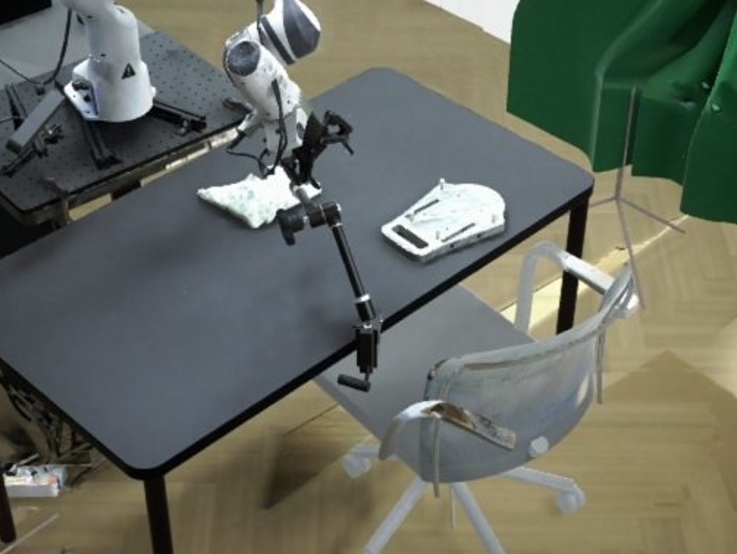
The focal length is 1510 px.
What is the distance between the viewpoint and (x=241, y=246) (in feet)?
10.30

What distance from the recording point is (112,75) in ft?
10.91

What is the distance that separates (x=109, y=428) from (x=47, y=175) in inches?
31.39

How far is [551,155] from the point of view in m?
3.40

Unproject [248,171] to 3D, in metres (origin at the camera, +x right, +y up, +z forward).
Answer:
(-0.265, 0.234, 3.349)

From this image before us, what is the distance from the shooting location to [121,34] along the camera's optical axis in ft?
10.73

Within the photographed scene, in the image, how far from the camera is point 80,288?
9.936 ft

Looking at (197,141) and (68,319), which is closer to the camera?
(68,319)

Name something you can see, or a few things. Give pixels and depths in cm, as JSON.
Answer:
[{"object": "translucent plate", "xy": [429, 225], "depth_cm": 316.0}]

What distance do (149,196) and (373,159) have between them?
507 mm

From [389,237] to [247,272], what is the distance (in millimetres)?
305

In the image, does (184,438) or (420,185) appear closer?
(184,438)

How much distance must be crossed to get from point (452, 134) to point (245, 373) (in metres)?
0.91

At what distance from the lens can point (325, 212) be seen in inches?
111.50

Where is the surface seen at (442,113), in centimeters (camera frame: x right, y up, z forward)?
(17.3, 38.0, 353.2)

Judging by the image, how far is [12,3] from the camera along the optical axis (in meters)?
3.83

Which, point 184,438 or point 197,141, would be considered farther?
point 197,141

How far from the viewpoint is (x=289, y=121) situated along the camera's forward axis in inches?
107.56
